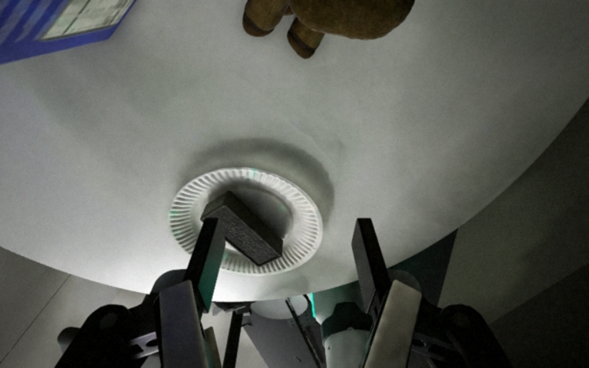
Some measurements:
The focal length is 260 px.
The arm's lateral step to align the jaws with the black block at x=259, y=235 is 0.05 m left.
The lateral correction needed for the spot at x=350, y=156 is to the right.
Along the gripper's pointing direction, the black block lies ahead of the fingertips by 0.14 m.
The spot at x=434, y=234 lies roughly 0.37 m from the fingertips.
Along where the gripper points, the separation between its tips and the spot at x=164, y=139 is 0.18 m.
